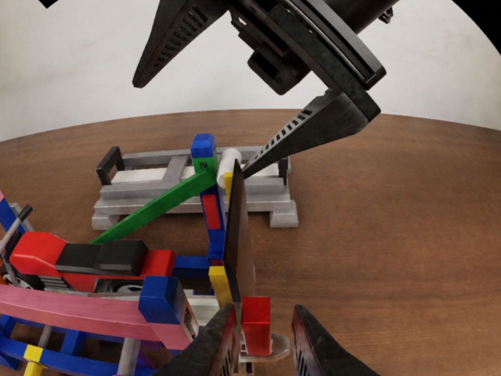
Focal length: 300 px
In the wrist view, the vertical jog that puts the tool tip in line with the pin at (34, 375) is 9.3 cm down.
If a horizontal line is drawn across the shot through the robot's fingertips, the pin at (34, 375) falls below it.
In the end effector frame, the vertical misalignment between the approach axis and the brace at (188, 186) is 2.0 cm up.
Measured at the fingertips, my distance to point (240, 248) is 3.3 cm.
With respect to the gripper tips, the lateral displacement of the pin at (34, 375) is 16.9 cm left.
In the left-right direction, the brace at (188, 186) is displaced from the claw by 4.3 cm left.
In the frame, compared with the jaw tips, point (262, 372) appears lower.
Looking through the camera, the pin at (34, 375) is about 14.8 cm away.
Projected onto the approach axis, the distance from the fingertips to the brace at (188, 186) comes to 8.1 cm.
